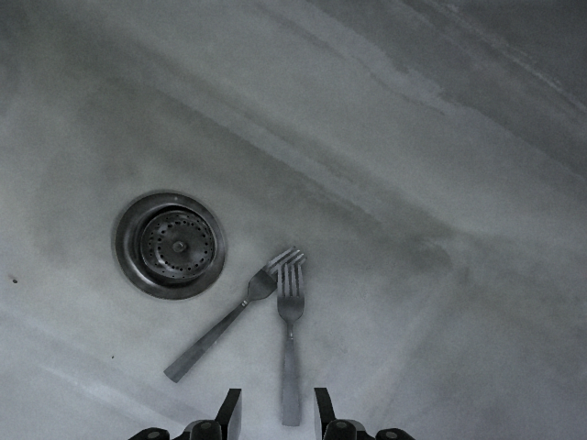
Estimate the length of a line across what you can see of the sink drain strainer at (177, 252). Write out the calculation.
Physical span ≈ 7.8 cm
Edge pixels: (177, 210), (177, 278)
Span in the image = 278 − 210 = 68 px
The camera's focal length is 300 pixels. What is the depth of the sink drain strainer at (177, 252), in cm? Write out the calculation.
Depth = focal length × physical span ÷ span in the image = 300 × 7.8 ÷ 68 = 34.4 cm
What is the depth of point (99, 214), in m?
0.303
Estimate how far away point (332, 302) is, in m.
0.314
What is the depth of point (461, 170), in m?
0.152
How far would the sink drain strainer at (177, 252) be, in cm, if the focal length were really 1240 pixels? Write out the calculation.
Depth = focal length × physical span ÷ span in the image = 1240 × 7.8 ÷ 68 = 142.2 cm
